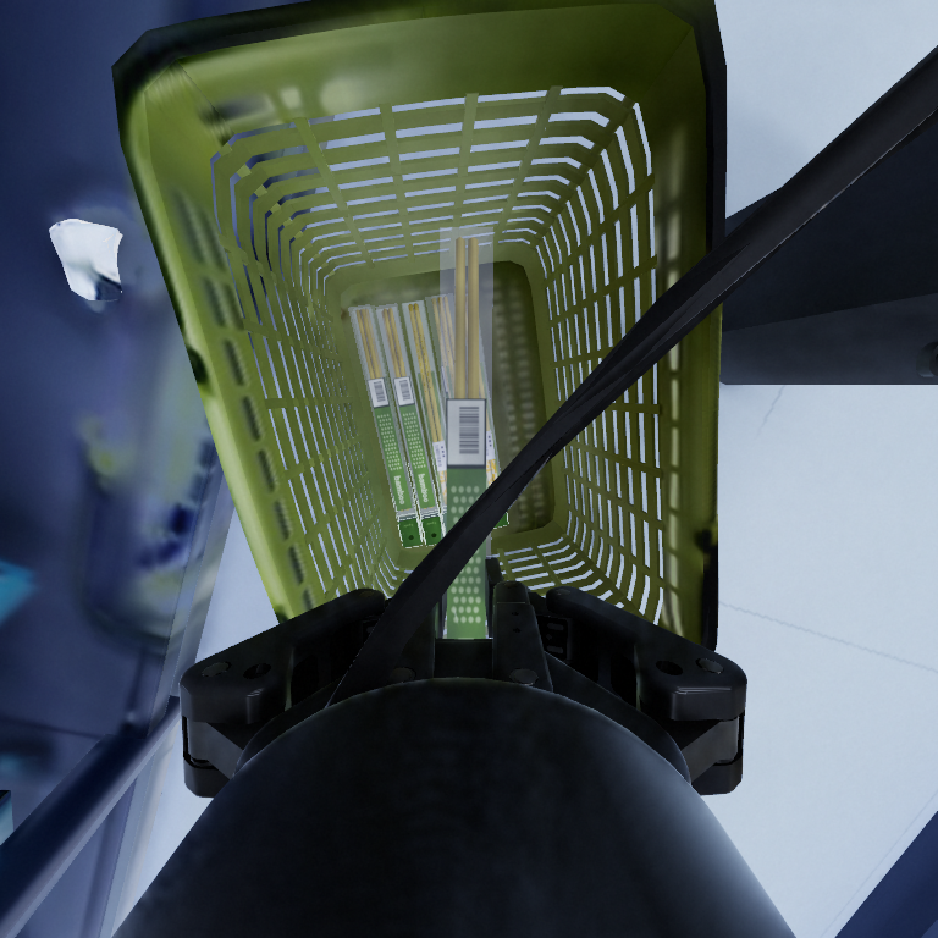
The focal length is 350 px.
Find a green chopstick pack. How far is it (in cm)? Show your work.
Position in the image: (467, 412)
Endpoints: (441, 383), (492, 383)
Size in pixels = 492 - 441 = 51 px
Real size ≈ 2.4 cm
Distance = focal length · real size / size in pixels = 350 · 2.4 / 51 = 16.5 cm
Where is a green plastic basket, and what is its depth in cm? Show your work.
Position in the image: (402, 53)
Endpoints: (182, 334), (725, 209)
Size in pixels = √((725 - 182)² + (334 - 209)²) = 557 px
Real size ≈ 29.7 cm
Distance = focal length · real size / size in pixels = 350 · 29.7 / 557 = 18.7 cm
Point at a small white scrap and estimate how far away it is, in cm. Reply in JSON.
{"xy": [82, 241], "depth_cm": 24.1}
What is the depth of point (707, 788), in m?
0.077
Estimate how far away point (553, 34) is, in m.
0.173
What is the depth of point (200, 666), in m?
0.083
